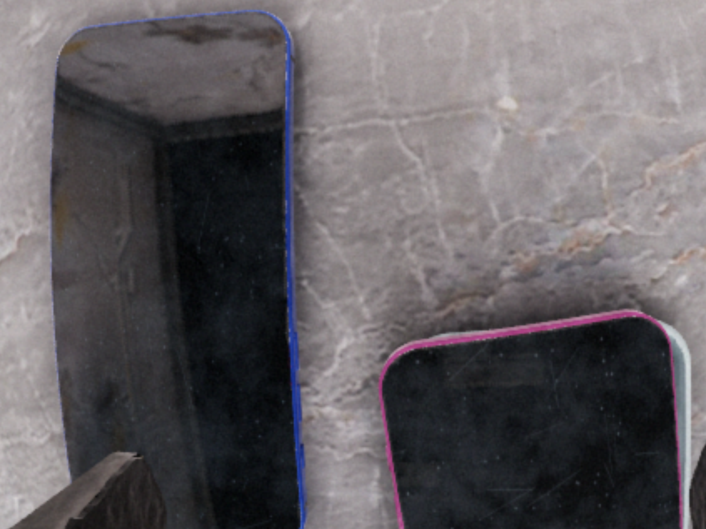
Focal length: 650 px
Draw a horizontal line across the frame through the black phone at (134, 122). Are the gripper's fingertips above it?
No.
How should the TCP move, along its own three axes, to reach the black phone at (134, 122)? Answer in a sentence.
Go 7.7 cm to the left, 3.2 cm up and 8.8 cm forward.
